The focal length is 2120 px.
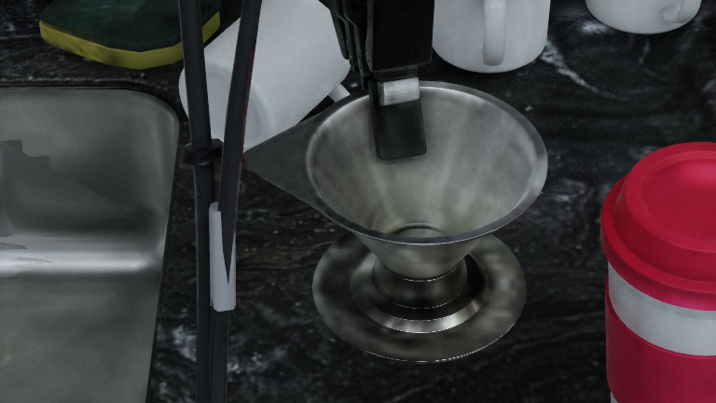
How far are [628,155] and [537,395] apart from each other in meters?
0.207

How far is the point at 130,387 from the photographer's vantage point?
4.308ft

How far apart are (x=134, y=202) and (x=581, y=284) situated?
337 millimetres

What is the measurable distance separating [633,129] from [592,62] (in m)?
0.069

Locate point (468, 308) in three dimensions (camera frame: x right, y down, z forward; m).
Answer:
(0.050, 0.048, 0.960)

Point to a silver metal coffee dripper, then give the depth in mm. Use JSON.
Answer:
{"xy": [424, 208], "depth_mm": 974}

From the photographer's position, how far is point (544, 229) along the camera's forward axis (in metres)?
1.203

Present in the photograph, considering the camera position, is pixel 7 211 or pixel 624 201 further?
pixel 7 211

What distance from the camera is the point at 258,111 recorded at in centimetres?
121.7

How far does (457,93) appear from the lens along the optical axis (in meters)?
0.961

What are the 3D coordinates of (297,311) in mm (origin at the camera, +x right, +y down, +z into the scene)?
(-33, 60, 1155)

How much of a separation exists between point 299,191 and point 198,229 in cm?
35.2

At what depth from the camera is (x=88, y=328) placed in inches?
53.39

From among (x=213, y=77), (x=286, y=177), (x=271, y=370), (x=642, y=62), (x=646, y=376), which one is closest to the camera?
(x=286, y=177)

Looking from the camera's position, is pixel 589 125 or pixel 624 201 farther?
pixel 589 125

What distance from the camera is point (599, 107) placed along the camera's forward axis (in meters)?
1.287

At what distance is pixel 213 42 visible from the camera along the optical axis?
1239 millimetres

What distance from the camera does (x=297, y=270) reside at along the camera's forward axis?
118.0cm
